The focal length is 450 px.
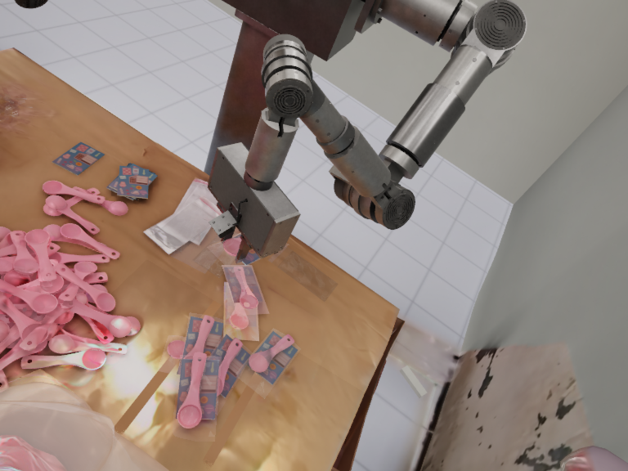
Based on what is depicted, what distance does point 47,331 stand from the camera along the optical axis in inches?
27.93

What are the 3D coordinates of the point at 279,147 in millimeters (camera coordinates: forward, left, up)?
(565, 43, 109)

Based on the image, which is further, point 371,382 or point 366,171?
point 371,382

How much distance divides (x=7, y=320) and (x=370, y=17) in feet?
2.700

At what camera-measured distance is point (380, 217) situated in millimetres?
758

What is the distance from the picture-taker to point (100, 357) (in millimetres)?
734

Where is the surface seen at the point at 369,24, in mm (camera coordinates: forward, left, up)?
(905, -110, 421)

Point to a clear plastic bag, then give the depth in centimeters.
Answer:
(191,229), 97.1 centimeters

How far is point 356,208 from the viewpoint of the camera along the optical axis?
80.3 centimetres

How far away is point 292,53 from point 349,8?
0.397 m

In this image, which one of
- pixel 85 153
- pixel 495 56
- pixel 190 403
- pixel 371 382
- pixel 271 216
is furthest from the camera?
pixel 371 382

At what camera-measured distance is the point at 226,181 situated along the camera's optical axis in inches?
25.94

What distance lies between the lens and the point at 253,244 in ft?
2.162

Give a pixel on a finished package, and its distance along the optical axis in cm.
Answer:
(203,405), 72.3 cm

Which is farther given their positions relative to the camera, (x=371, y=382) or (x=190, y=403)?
(x=371, y=382)

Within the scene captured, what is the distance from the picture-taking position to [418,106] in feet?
2.584

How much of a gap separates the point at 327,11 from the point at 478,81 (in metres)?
0.316

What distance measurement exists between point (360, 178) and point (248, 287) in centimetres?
36.9

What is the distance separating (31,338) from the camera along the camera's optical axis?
27.17 inches

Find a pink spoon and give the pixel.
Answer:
(99, 295)
